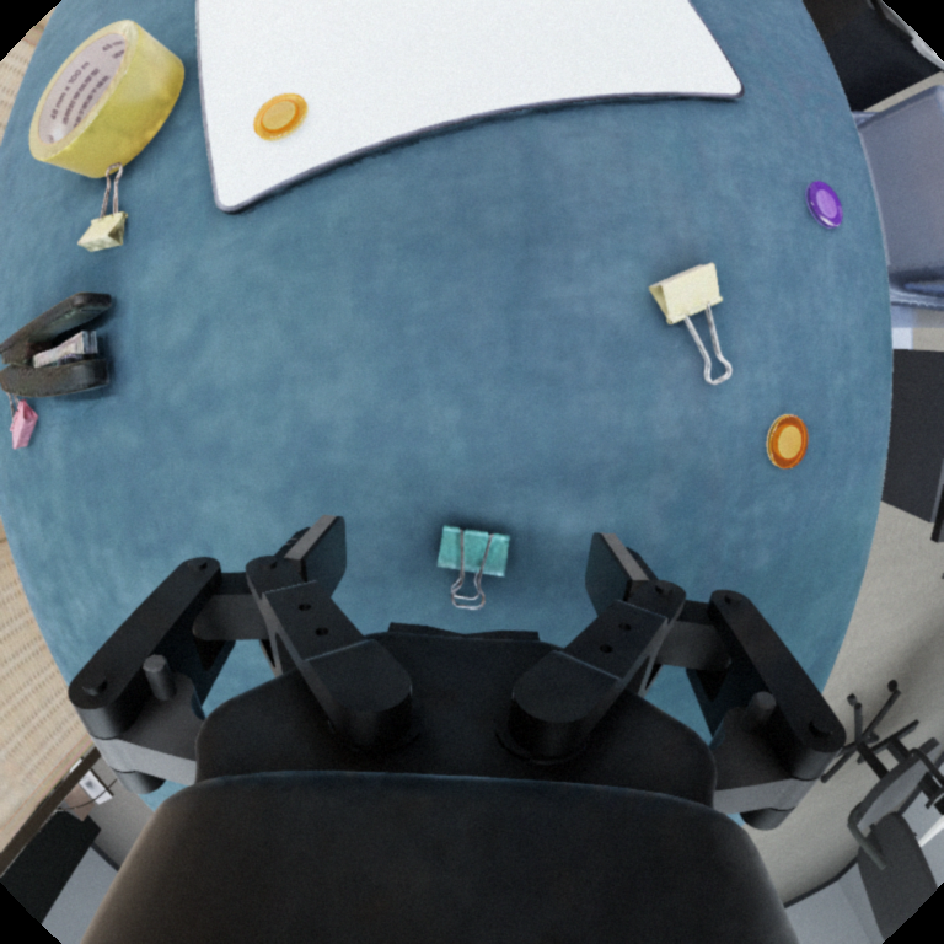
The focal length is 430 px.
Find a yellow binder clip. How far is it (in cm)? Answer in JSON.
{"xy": [697, 291], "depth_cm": 16.8}
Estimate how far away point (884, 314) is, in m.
0.172
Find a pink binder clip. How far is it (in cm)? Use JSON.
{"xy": [21, 428], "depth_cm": 18.2}
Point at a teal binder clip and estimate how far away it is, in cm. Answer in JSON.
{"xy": [483, 553], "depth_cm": 19.8}
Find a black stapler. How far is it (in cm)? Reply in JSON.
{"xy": [31, 369], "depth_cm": 16.2}
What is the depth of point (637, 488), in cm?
20.1
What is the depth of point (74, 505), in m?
0.210
